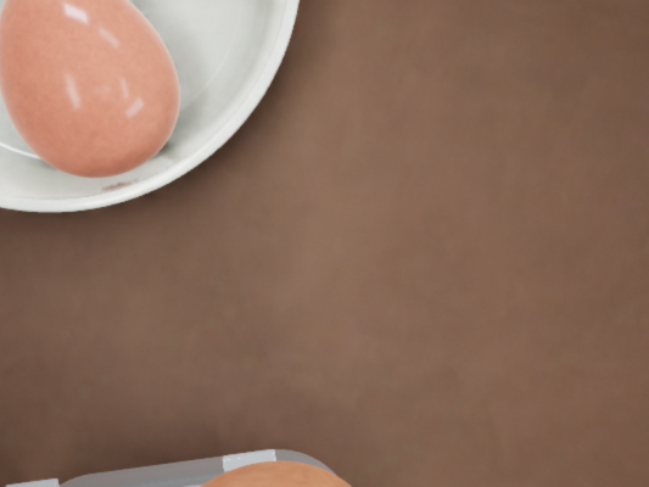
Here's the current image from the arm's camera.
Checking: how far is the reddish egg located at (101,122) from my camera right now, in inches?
The camera is 8.0 in from the reddish egg located at (101,122).
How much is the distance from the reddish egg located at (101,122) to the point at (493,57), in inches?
~4.2 in
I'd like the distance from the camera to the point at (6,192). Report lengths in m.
It's roughly 0.213 m from the lens.
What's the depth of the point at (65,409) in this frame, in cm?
25.2 cm, roughly.
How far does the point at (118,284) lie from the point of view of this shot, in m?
About 0.249 m from the camera.
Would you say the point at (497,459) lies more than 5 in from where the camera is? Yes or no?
yes
